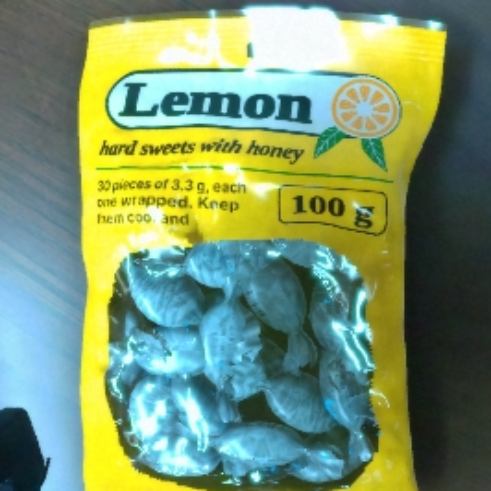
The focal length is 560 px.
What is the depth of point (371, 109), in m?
0.153
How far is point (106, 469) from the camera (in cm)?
16.5
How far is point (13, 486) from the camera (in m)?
0.083
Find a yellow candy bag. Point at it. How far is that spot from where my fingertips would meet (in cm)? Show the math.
Where the fingertips would meet: at (276, 435), depth ≈ 9.4 cm
Yellow candy bag: at (299, 222), depth ≈ 15.4 cm
Forward = object depth − fingertip depth = 15.4 − 9.4 = 6.0 cm
Right of the fingertips ≈ 0.7 cm
Down from the fingertips ≈ -3.9 cm
Straight-line distance = √(forward² + right² + down²) = √(6.0² + 0.7² + (-3.9)²) = 7.2 cm
